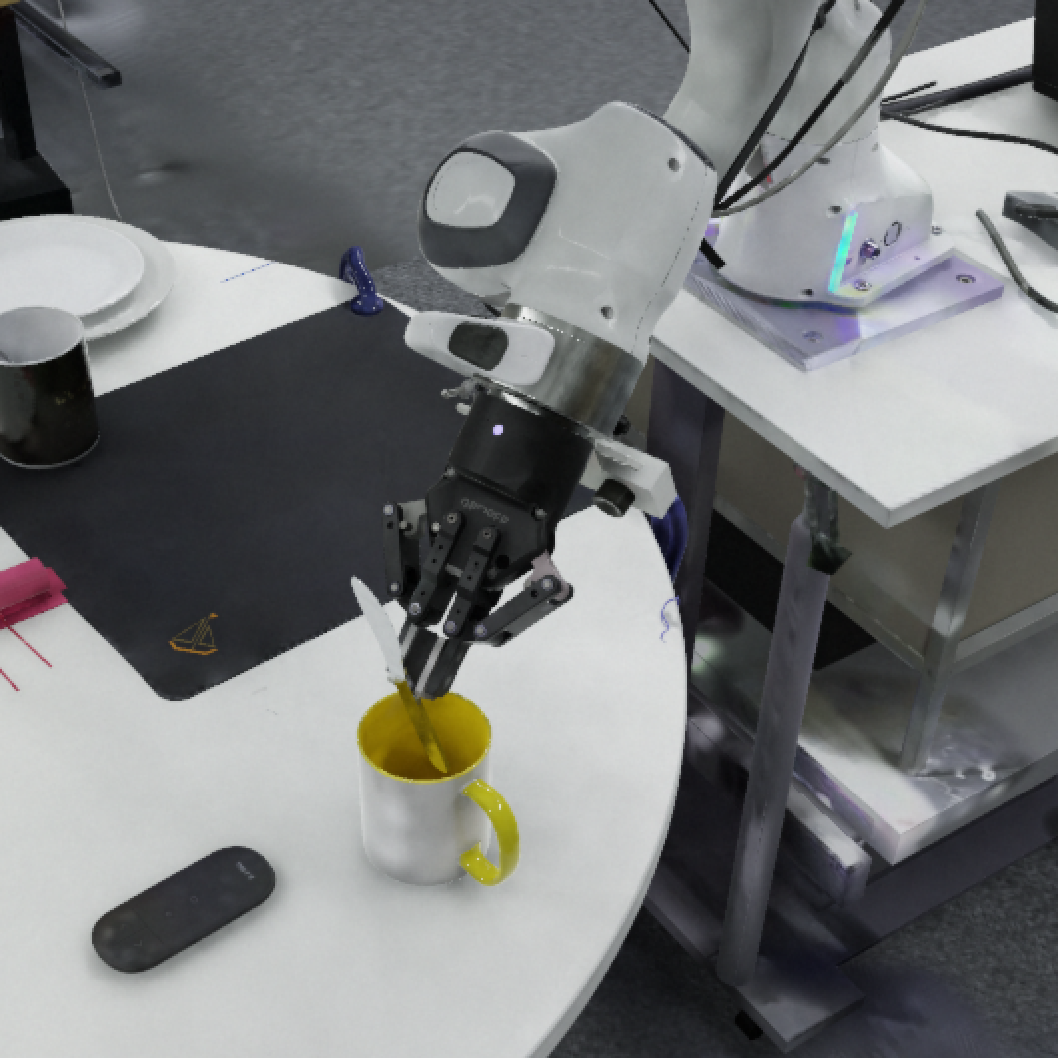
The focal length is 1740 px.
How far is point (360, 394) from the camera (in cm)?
148.6
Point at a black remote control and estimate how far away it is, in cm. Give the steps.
Position in the image: (154, 939)
Opposite edges: (99, 957), (267, 861)
Apparent span = √((267 − 99)² + (957 − 861)²) = 193 px
Physical span ≈ 11.9 cm
Depth = focal length × physical span / apparent span = 1740 × 11.9 / 193 = 107.3 cm
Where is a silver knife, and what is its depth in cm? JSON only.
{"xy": [424, 729], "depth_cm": 104.3}
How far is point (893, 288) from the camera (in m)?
1.526
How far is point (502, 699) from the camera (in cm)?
120.5
